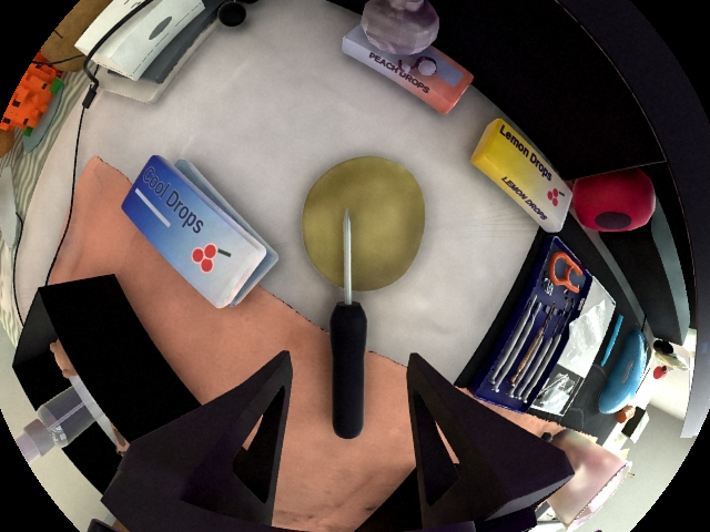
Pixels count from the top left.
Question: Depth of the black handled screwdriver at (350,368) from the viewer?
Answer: 13.5 cm from the camera.

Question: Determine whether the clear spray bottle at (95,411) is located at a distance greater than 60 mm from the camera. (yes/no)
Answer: yes

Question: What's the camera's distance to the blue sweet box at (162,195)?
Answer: Depth: 10.6 cm.

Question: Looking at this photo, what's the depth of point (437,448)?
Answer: Around 7.8 cm.

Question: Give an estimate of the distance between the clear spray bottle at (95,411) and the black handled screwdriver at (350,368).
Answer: Around 18.3 cm.

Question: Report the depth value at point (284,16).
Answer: About 13.2 cm.

